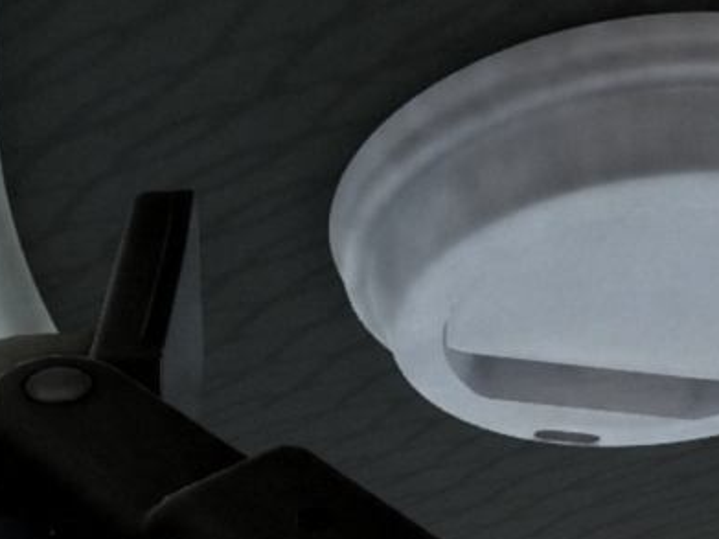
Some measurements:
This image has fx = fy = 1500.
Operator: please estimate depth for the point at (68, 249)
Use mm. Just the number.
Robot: 231
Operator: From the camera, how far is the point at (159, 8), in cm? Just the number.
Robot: 18.7
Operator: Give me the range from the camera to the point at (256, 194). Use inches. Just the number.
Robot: 8.7
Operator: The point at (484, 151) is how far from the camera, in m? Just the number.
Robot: 0.197
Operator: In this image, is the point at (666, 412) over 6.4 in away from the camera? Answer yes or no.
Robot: yes
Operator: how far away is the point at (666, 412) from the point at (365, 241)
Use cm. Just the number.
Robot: 6.0
